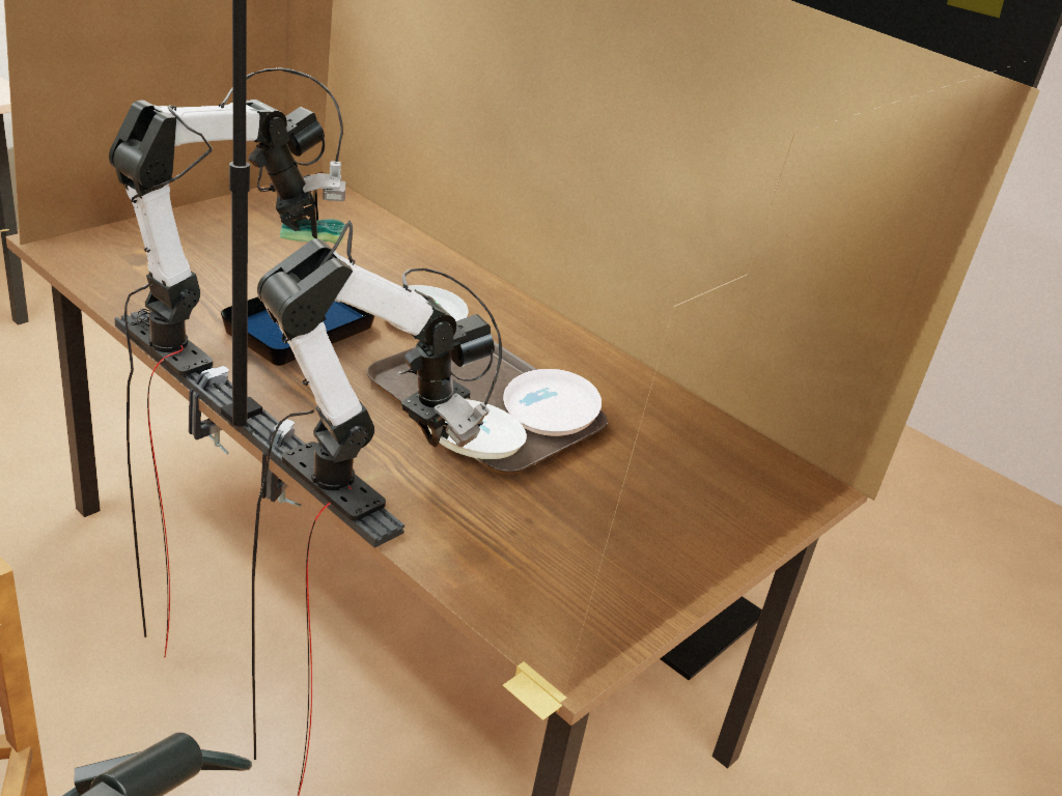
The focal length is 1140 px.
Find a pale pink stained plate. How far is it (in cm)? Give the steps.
Pixel: (538, 404)
Edges: (504, 402), (601, 402)
Size in pixels = 601 - 504 = 97 px
Physical size ~ 18.4 cm
Distance from the camera = focal length * physical size / size in pixels = 1140 * 18.4 / 97 = 216.2 cm
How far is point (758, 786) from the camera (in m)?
2.459
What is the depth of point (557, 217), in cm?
240.9
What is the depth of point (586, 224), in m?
2.358
